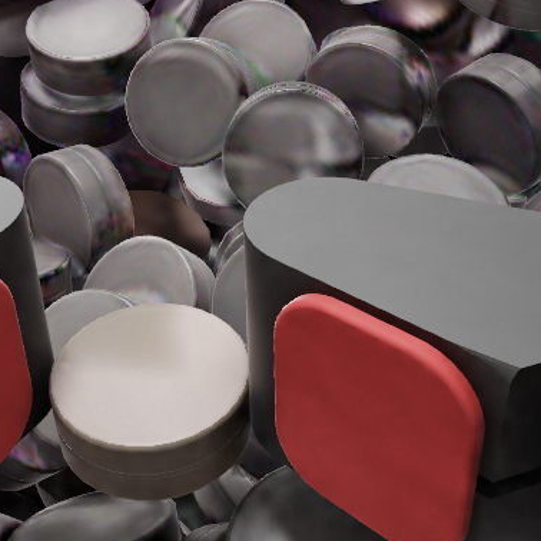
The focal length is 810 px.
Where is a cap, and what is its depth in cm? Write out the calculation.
Location: (115, 23)
Endpoints: (28, 47), (151, 37)
Size in pixels = sqrt((151 - 28)^2 + (47 - 37)^2) = 123 px
Actual size: about 3.2 cm
Depth = focal length * actual size / size in pixels = 810 * 3.2 / 123 = 21.1 cm
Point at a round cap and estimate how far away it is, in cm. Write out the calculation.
Location: (125, 392)
Endpoints: (51, 407), (248, 397)
Size in pixels = sqrt((248 - 51)^2 + (407 - 397)^2) = 197 px
Actual size: about 3.1 cm
Depth = focal length * actual size / size in pixels = 810 * 3.1 / 197 = 12.7 cm
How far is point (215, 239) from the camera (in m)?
0.250
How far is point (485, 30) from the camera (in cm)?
24.0
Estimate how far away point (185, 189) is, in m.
0.247
